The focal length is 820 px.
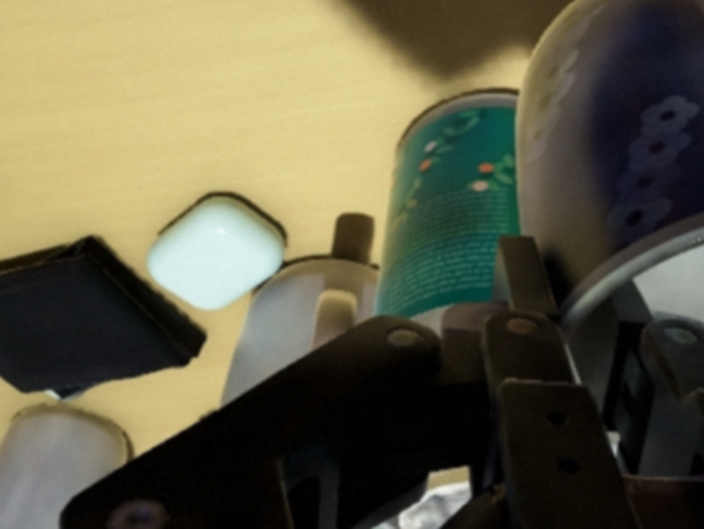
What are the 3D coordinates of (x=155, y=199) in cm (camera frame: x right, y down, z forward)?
(-8.4, -2.8, 36.6)

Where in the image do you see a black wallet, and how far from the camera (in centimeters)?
(48, 323), 41.1 centimeters

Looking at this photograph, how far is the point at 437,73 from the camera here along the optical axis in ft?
0.989

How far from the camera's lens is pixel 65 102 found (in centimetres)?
33.3

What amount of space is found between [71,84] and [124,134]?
27 millimetres

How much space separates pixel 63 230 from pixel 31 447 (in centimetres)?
15.4

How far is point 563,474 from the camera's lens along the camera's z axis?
0.084 metres

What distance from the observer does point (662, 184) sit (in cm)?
13.6

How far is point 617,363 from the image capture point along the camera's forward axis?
5.21 inches

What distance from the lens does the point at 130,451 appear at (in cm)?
53.4

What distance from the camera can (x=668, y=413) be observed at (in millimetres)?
109

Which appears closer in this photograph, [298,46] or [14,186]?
[298,46]

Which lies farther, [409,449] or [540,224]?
[540,224]

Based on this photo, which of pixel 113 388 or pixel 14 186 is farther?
pixel 113 388

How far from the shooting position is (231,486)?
88 millimetres

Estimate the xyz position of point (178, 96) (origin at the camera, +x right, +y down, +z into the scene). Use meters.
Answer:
(-0.066, -0.064, 0.324)

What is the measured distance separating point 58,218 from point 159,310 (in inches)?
2.47

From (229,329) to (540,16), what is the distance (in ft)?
0.754
